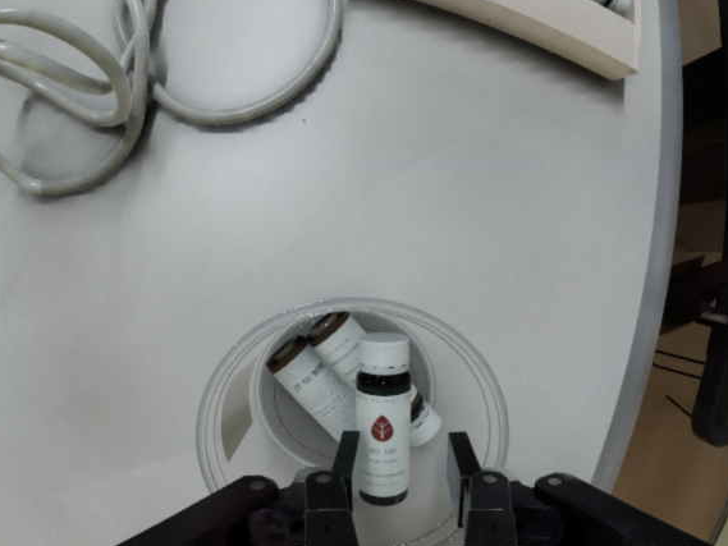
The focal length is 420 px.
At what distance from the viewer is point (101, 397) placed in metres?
0.206

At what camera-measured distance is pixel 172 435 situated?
0.211 m

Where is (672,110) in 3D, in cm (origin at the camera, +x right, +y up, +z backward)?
(22.6, 11.8, -23.7)

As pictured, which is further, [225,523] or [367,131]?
[367,131]

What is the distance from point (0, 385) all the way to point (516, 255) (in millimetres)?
333

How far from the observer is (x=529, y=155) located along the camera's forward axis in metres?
0.220

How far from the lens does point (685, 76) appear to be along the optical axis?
0.341 m

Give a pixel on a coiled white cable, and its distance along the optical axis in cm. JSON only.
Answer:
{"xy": [119, 70], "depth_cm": 14.7}

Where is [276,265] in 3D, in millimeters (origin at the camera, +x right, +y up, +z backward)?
(-44, 4, -212)

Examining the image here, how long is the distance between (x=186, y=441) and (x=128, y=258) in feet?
0.343

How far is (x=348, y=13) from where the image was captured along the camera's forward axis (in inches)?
8.20

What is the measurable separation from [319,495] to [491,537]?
4.8 centimetres

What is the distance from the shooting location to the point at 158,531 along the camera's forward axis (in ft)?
0.264

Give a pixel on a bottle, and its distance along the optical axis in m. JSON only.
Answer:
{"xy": [374, 412], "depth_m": 0.169}

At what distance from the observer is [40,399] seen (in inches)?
7.96

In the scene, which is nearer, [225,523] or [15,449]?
[225,523]

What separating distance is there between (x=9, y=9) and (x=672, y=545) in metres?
0.263

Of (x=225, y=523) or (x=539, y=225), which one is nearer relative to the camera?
(x=225, y=523)

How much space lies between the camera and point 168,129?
203 mm
